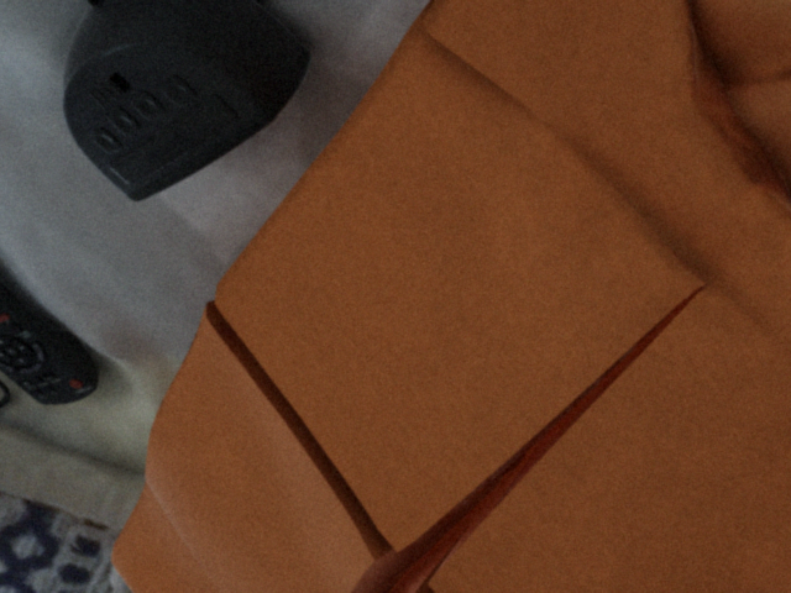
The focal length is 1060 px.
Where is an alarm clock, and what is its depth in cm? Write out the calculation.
Pixel: (151, 124)
Endpoints: (71, 138), (264, 9)
Size in pixels = sqrt((264 - 71)^2 + (138 - 9)^2) = 232 px
Actual size ≈ 9.4 cm
Depth = focal length * actual size / size in pixels = 1060 * 9.4 / 232 = 42.9 cm
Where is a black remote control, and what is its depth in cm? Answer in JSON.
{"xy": [19, 344], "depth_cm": 60.8}
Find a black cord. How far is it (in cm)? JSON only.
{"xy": [5, 402], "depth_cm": 69.8}
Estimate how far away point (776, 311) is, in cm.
29.3
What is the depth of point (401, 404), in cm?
35.9
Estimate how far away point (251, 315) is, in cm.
38.7
